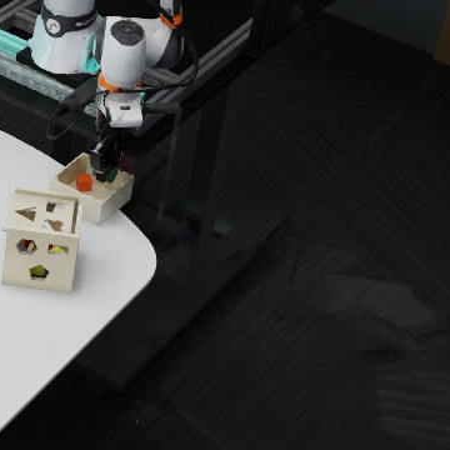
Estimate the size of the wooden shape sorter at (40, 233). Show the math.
Physical size ~ 19.7 cm
Edges: (32, 288), (47, 190)
Size in pixels = sqrt((47 - 32)**2 + (288 - 190)**2) = 99 px
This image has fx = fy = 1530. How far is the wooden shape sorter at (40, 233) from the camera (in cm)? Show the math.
Distance from the camera = focal length * physical size / size in pixels = 1530 * 19.7 / 99 = 304.5 cm
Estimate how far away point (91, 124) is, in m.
3.339
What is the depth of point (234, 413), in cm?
390.9
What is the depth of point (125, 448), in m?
3.762
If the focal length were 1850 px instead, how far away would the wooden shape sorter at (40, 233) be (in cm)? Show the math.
Distance from the camera = focal length * physical size / size in pixels = 1850 * 19.7 / 99 = 368.1 cm
